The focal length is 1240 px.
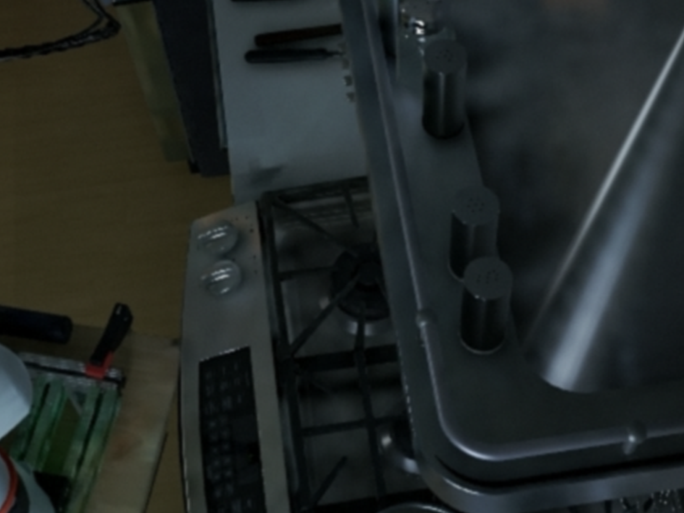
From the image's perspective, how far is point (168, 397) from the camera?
176.4 cm

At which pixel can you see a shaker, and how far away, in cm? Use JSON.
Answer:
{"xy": [477, 326], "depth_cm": 81.9}

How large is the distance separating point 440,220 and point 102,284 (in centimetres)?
205.0

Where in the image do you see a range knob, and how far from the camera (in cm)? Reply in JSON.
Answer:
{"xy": [223, 274], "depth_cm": 177.3}

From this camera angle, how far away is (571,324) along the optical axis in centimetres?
82.0

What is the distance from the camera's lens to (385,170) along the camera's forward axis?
933mm

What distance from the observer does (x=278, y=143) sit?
1.93 m

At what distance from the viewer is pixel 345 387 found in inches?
69.01

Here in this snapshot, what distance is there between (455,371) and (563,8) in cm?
26.2

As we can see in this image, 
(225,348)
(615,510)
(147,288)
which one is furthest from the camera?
(147,288)

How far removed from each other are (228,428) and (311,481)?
13.4 cm

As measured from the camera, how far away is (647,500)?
5.144 ft

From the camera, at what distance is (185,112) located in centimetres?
276.8

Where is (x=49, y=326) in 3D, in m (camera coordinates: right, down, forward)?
(-0.413, 0.098, 1.776)

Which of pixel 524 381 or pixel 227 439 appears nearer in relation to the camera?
pixel 524 381

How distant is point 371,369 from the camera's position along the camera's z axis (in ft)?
5.79

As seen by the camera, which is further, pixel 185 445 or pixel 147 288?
pixel 147 288

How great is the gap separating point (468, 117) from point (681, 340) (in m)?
0.25

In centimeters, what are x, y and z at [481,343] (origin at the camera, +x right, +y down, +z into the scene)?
(9.5, 6.0, 84.1)
